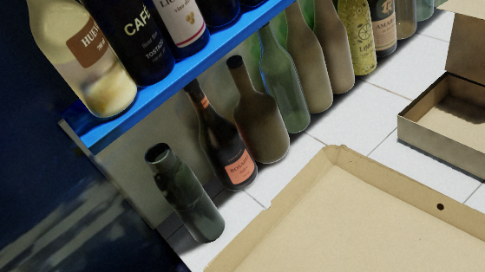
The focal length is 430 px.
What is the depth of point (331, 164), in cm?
81.3
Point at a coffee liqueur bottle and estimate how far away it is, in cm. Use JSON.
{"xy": [125, 27], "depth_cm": 60.1}
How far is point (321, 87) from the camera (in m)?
0.96
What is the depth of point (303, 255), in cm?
71.6
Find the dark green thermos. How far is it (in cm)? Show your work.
Position in the image: (196, 220)
Edge pixels: (175, 211), (204, 190)
Apparent size = sqrt((204 - 175)^2 + (211 - 190)^2) = 36 px
True size ≈ 7.0 cm
Distance from the camera = focal length * true size / apparent size = 430 * 7.0 / 36 = 83.6 cm
